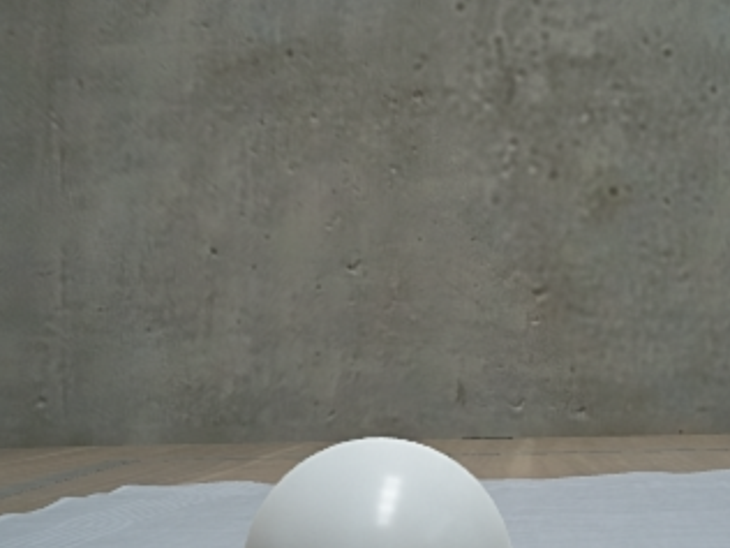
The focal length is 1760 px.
which of the white napkin located at (659, 512) and the spot at pixel (382, 102) does the camera see from farther away
Reply in plain English. -> Comparing how far the white napkin located at (659, 512) and the spot at pixel (382, 102) are from the camera, the farther is the spot at pixel (382, 102).
Give an estimate of the distance between the spot at pixel (382, 102) and the spot at pixel (571, 292). No need to be exact. Reply in plain English. -> Measured in 3D, the distance from the spot at pixel (382, 102) to the spot at pixel (571, 292) is 21 cm.
The spot at pixel (192, 329) to the white napkin located at (659, 512), how far? No need to be exact. Reply in plain English. -> distance from the spot at pixel (192, 329) to the white napkin located at (659, 512) is roughly 78 cm
